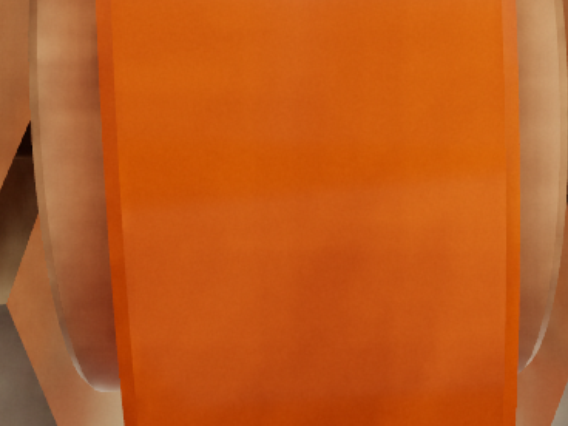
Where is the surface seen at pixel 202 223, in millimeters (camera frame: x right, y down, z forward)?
(-2, 0, 25)

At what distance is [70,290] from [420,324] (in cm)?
2.0

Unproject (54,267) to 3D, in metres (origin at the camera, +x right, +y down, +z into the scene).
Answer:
(-0.009, 0.002, 0.041)

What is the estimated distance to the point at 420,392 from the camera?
26 millimetres

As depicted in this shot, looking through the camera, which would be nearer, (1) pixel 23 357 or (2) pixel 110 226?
(2) pixel 110 226

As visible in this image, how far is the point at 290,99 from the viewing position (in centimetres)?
2.4

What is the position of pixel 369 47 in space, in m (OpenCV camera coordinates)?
(0.002, -0.004, 0.024)

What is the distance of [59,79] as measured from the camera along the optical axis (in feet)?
0.130

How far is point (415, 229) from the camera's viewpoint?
2.5 centimetres

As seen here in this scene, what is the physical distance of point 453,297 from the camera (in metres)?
0.025

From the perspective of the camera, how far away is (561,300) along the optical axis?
50 mm

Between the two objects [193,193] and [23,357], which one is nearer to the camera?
[193,193]

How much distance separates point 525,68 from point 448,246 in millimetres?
17

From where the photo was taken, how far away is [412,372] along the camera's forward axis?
25 millimetres

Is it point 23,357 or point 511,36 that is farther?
point 23,357

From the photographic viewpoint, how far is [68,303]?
0.042 metres

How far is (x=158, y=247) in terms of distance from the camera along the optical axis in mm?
25
